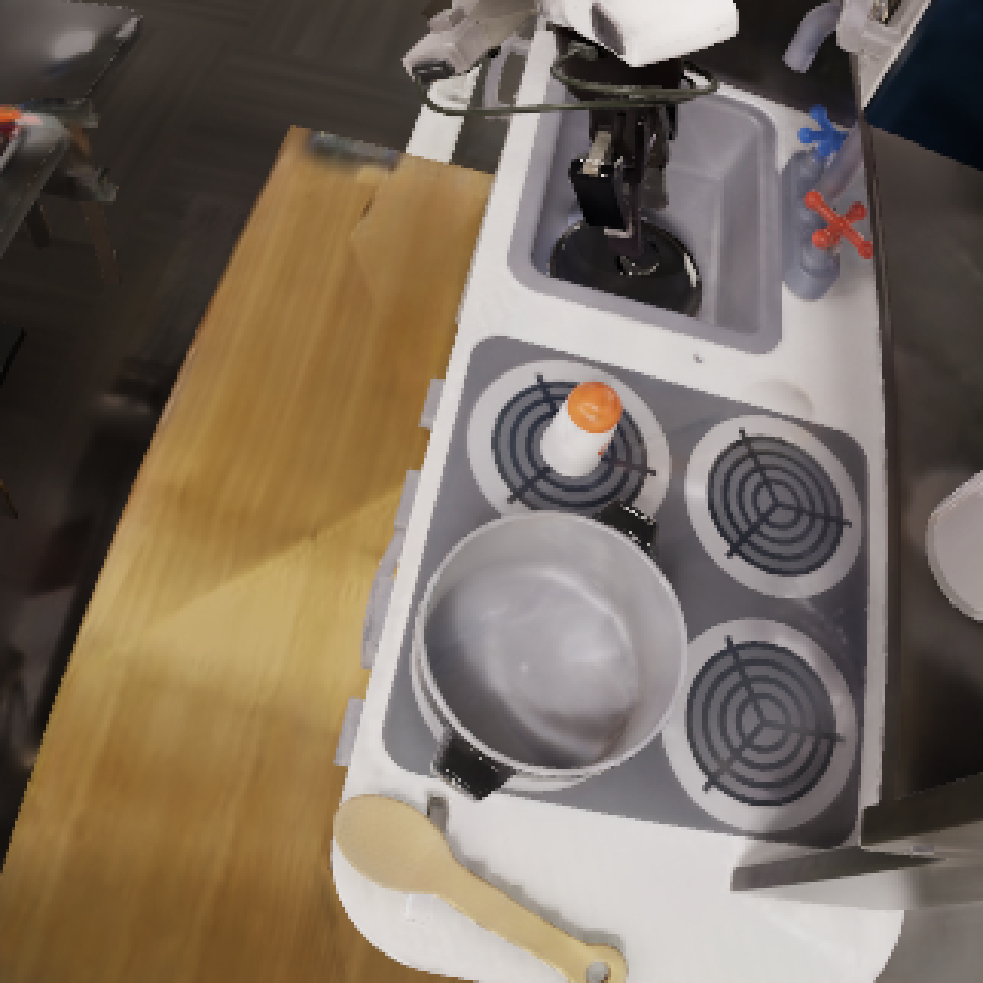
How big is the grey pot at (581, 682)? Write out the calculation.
Real size ≈ 12.9 cm
Edge pixels: (412, 677), (683, 615)
Apparent size = √((683 − 412)² + (677 − 615)²) = 278 px
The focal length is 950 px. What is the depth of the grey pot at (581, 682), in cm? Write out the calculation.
Distance from the camera = focal length × real size / apparent size = 950 × 12.9 / 278 = 44.1 cm
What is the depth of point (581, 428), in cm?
48.5
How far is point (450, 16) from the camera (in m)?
0.500
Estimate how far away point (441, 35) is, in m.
0.504
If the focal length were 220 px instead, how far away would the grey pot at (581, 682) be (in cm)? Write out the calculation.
Distance from the camera = focal length × real size / apparent size = 220 × 12.9 / 278 = 10.2 cm
